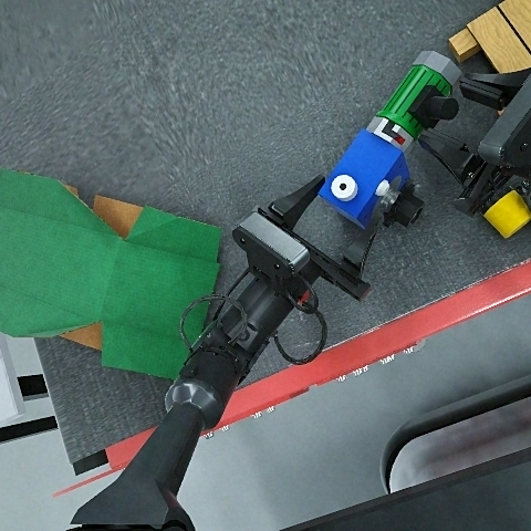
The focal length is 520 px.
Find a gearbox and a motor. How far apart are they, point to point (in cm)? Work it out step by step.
Gearbox: pixel (373, 152), depth ≈ 58.0 cm
Motor: pixel (425, 79), depth ≈ 56.7 cm
Difference in the image plane ≈ 9.3 cm
Depth difference = 58.0 − 56.7 = 1.3 cm
Total distance = √(difference in the image plane² + depth difference²) = √(9.3² + 1.3²) = 9.4 cm
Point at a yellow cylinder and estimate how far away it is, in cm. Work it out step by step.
Position in the image: (506, 221)
Edges: (493, 197), (522, 226)
Size in pixels = √((522 − 493)² + (226 − 197)²) = 41 px
Actual size ≈ 4.5 cm
Depth = focal length × actual size ÷ size in pixels = 520 × 4.5 ÷ 41 = 57.1 cm
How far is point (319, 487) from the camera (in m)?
1.432
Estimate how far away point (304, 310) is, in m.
0.552
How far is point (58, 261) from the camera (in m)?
0.727
